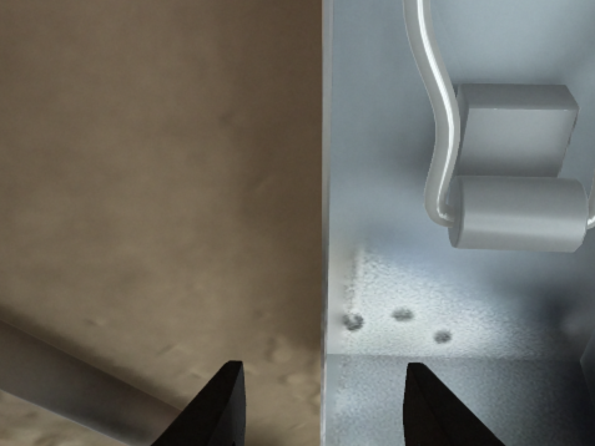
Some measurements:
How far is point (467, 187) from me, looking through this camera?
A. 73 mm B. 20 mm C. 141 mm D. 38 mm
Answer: C
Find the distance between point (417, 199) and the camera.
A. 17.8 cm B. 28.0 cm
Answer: A
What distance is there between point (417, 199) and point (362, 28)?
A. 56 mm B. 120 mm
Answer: A
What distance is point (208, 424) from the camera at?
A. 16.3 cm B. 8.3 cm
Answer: B
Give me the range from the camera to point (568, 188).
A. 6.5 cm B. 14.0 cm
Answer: B
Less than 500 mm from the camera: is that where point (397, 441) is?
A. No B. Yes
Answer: B
